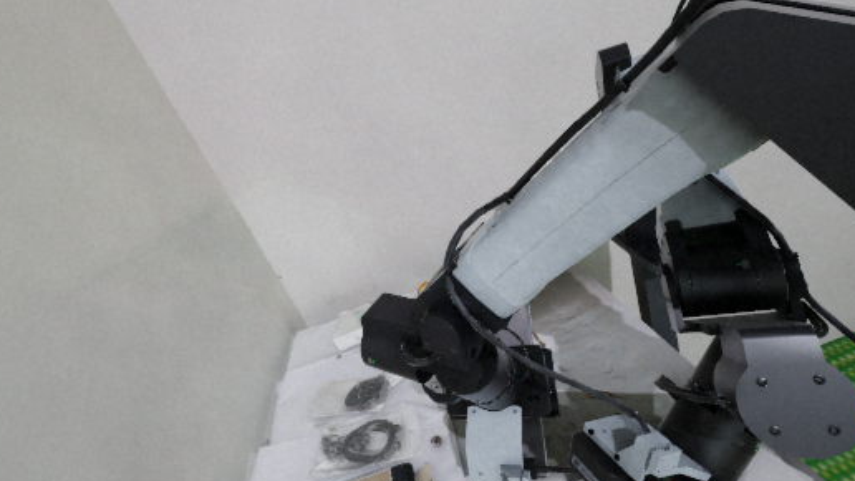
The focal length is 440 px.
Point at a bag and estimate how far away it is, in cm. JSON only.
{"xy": [400, 430], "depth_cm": 58.1}
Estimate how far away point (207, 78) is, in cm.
84.9
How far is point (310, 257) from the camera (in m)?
0.989
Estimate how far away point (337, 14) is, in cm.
82.7
